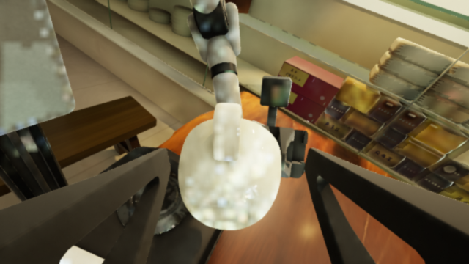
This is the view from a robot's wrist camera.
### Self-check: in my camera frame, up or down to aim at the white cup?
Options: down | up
down

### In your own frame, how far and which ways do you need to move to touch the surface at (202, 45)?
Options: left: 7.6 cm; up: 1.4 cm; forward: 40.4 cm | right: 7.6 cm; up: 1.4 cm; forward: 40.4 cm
left: 7.6 cm; up: 1.4 cm; forward: 40.4 cm

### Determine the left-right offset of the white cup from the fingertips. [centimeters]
left: 0.8 cm

